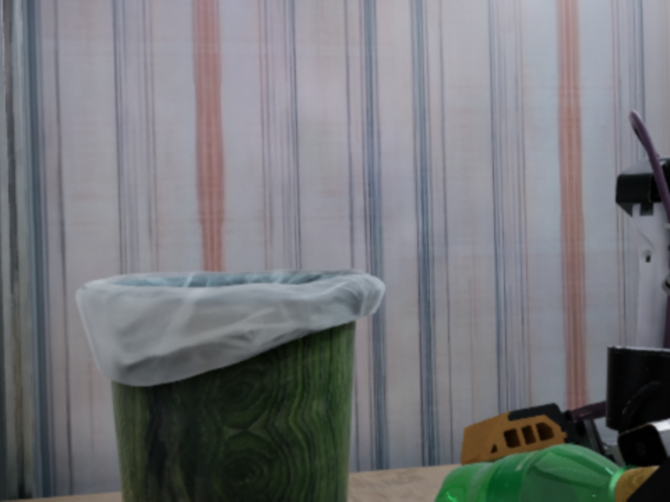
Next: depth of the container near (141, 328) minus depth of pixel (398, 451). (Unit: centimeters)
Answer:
-54.3 centimeters
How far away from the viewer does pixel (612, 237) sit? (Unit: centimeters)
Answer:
118.2 centimeters
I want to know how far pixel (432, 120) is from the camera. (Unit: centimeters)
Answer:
112.0 centimeters
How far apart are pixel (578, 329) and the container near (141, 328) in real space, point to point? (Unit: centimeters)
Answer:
78.4 centimeters
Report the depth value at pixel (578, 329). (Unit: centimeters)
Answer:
117.1 centimeters
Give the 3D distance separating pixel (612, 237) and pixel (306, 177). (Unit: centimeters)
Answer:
46.6 centimeters
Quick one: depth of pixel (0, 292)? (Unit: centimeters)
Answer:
107.0 centimeters
